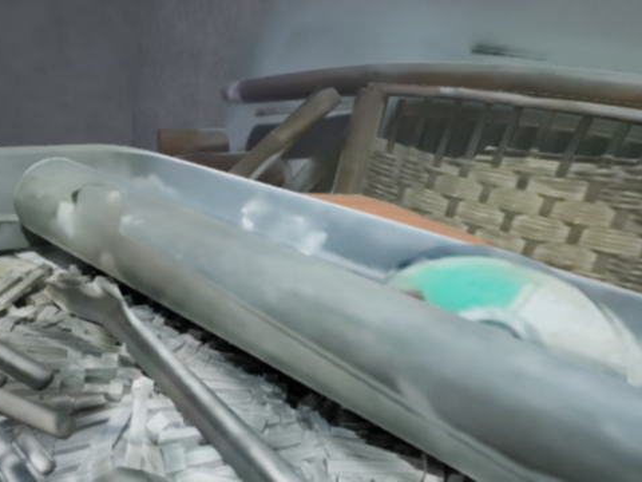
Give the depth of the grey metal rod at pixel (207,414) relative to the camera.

About 116 mm from the camera.

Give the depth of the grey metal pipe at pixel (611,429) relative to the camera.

About 100 mm from the camera.

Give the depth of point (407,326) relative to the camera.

About 119 mm from the camera.

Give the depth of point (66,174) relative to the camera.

About 177 mm from the camera.

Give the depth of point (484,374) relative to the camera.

About 109 mm from the camera.

